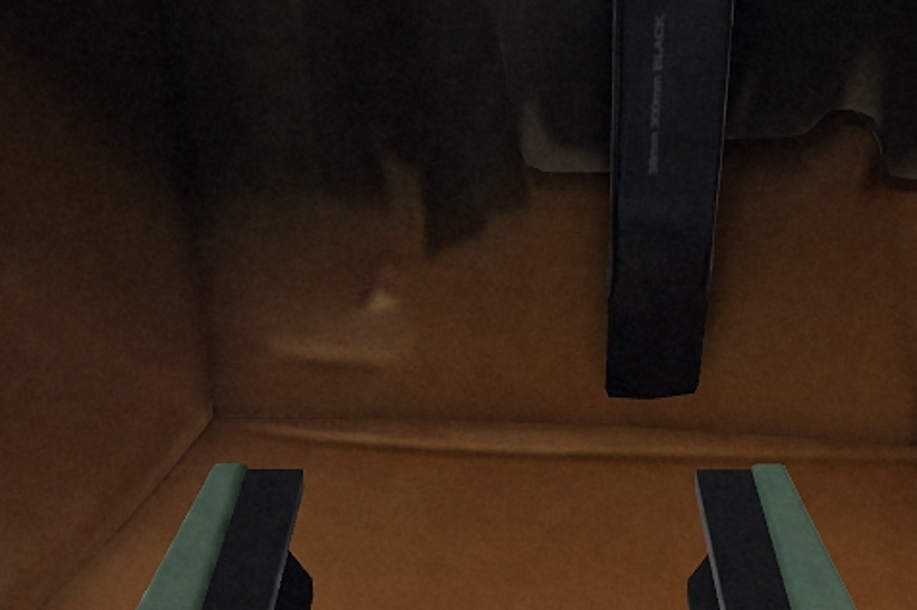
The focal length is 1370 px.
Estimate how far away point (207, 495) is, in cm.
17.7
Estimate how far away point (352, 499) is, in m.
0.519
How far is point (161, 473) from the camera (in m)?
0.527
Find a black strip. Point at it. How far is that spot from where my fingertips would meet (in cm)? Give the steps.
Where the fingertips would meet: pixel (499, 517), depth ≈ 19.3 cm
Black strip: pixel (694, 39), depth ≈ 45.7 cm
Forward = object depth - fingertip depth = 45.7 - 19.3 = 26.4 cm
Right of the fingertips ≈ 6.2 cm
Down from the fingertips ≈ -13.2 cm
Straight-line distance = √(forward² + right² + down²) = √(26.4² + 6.2² + (-13.2)²) = 30.2 cm
